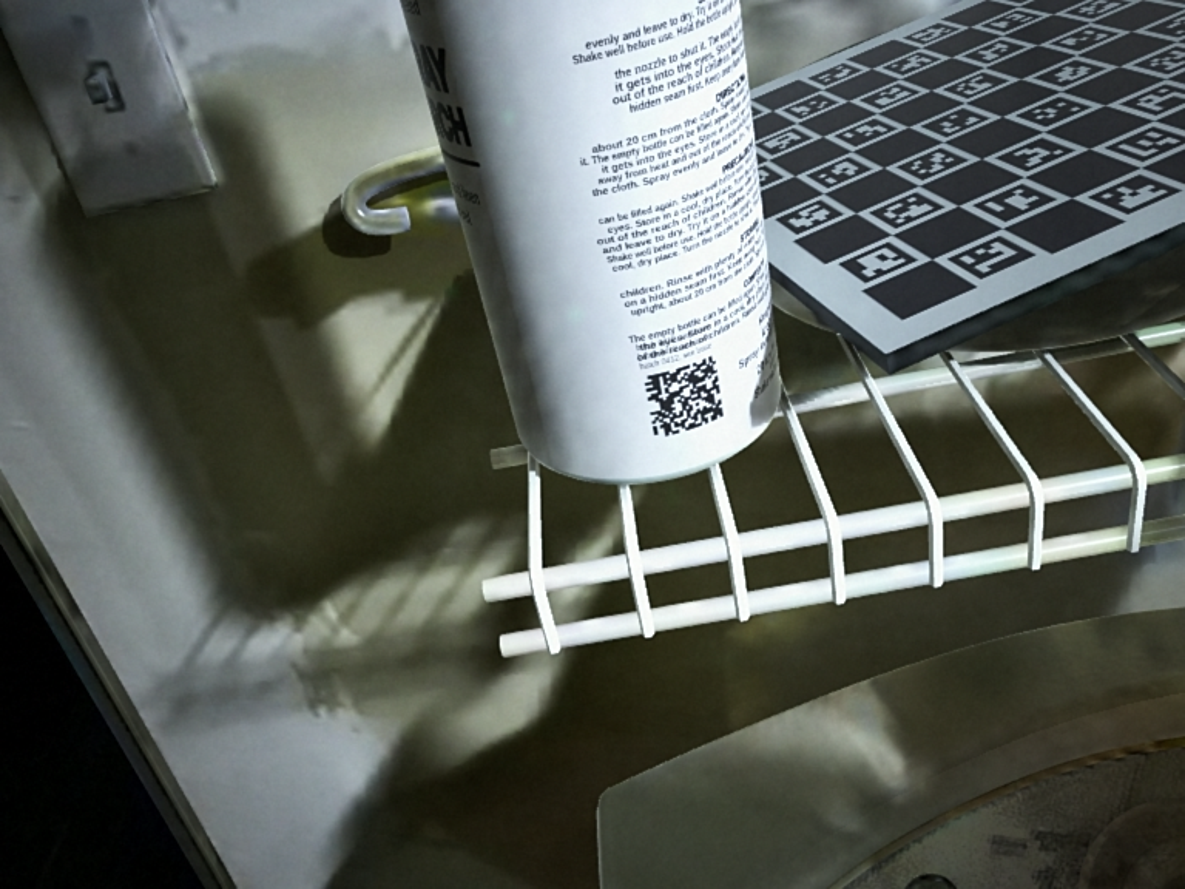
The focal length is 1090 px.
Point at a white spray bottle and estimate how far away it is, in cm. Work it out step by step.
Location: (650, 286)
Opposite edges: (467, 248), (762, 215)
Size in pixels = √((762 - 467)² + (248 - 215)²) = 297 px
Physical size ≈ 7.6 cm
Distance = focal length × physical size / size in pixels = 1090 × 7.6 / 297 = 27.9 cm
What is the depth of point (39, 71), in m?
0.508
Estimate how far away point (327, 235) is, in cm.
56.5
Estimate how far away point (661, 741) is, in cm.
78.1
